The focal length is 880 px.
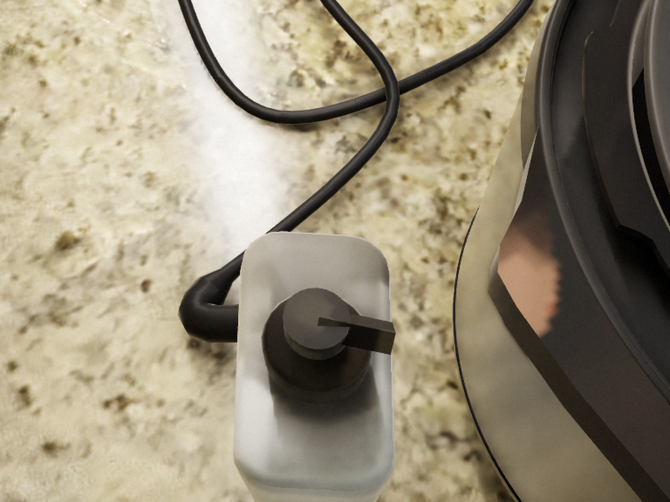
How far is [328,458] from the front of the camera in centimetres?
20.4

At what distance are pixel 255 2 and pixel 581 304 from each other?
0.326 metres

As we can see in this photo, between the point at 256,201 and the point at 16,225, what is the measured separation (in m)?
0.115

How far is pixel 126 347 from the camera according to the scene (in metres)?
0.400

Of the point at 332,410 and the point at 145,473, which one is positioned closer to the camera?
the point at 332,410

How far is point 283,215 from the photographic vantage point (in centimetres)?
42.7

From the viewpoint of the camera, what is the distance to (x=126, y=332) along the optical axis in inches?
15.84

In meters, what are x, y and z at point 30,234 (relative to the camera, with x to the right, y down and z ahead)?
(-0.145, -0.008, 0.421)

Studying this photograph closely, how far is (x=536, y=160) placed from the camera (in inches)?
8.66

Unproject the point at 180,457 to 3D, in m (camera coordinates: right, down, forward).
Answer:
(-0.067, 0.089, 0.380)

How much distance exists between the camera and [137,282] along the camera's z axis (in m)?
0.412

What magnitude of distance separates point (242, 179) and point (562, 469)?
22.5 cm

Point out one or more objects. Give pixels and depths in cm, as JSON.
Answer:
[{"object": "black power cord", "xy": [494, 37], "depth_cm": 46.1}]

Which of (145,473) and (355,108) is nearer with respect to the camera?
(145,473)

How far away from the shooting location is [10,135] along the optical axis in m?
0.442

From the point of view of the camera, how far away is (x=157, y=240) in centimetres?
42.0

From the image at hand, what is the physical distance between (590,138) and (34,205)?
29.8cm

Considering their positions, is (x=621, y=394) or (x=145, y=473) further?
(x=145, y=473)
